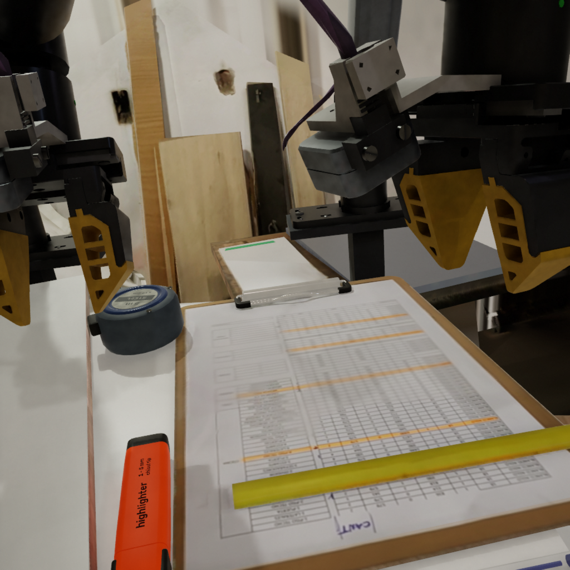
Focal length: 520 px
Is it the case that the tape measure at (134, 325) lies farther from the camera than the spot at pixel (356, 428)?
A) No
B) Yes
B) Yes

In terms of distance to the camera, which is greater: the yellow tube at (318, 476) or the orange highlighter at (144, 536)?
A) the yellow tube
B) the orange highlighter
A) the yellow tube

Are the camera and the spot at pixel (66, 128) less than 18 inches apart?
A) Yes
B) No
A) Yes

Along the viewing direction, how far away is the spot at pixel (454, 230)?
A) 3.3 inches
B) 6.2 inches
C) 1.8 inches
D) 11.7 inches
D) 11.7 inches

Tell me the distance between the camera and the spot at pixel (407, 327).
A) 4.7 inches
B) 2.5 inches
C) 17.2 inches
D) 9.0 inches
C) 17.2 inches

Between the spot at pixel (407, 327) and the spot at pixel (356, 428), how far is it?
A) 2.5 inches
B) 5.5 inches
B) 5.5 inches

